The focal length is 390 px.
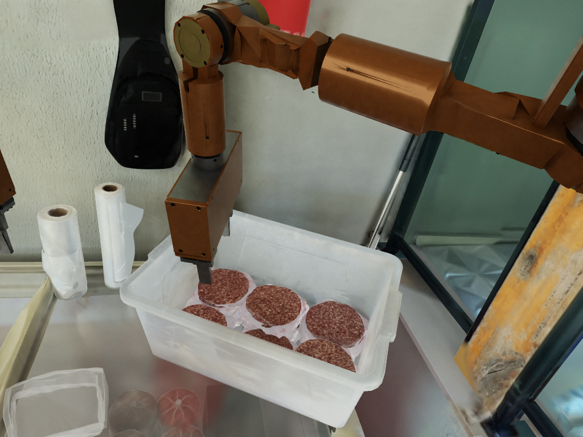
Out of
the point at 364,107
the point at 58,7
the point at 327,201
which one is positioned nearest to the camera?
the point at 364,107

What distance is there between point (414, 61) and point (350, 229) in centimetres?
104.9

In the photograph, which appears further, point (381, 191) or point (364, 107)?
point (381, 191)

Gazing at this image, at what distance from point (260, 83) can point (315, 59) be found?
70.1 centimetres

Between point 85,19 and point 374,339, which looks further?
point 85,19

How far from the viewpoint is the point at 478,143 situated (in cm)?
30.3

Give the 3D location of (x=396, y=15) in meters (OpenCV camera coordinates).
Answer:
(0.263, -0.509, 0.971)

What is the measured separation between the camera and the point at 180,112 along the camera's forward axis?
2.723 feet

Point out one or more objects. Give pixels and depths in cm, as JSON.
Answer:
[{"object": "tall white plastic bag roll", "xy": [116, 246], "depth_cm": 84.8}, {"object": "black sling bag", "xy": [138, 145], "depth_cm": 82.4}, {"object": "pole", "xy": [407, 159], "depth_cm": 117.7}, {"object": "short white plastic bag roll", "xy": [53, 226], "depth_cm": 75.2}]

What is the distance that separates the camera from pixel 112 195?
0.78 metres

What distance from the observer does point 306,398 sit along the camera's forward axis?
66.7 centimetres

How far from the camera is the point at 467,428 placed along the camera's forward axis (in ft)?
2.75

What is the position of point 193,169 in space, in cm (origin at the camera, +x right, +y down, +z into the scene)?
(-10.9, -5.4, 43.3)

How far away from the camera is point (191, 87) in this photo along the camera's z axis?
367mm

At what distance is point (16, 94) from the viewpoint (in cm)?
78.4

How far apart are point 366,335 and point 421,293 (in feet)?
1.37

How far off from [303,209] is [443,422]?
692 millimetres

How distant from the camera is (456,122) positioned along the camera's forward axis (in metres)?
0.30
